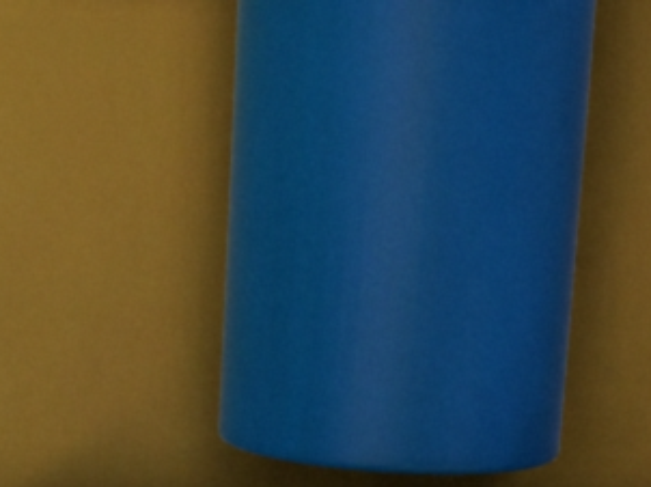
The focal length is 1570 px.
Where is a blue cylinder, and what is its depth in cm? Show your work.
Pixel: (391, 205)
Endpoints: (228, 224), (577, 240)
Size in the image = √((577 - 228)² + (240 - 224)²) = 349 px
Actual size ≈ 2.8 cm
Distance = focal length · actual size / size in the image = 1570 · 2.8 / 349 = 12.6 cm
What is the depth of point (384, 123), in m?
0.120
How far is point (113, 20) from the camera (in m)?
0.147
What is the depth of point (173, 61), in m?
0.147
